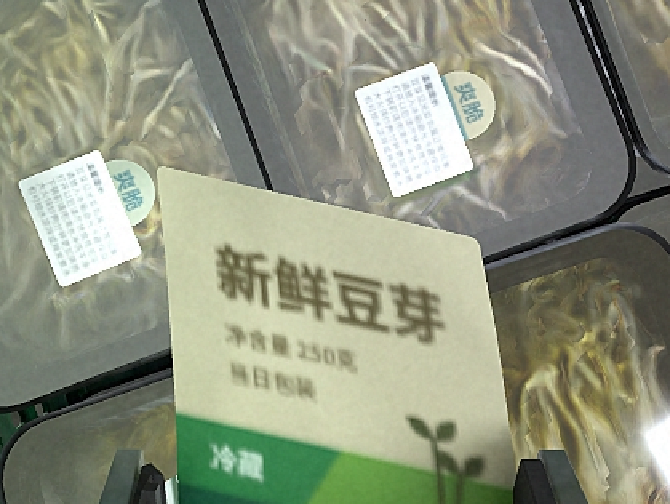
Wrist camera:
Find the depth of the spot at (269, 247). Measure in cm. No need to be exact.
12cm
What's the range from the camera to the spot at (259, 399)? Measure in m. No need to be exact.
0.12m
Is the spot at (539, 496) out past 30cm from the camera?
no
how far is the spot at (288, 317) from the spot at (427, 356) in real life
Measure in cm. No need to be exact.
2cm
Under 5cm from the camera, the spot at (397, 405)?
no
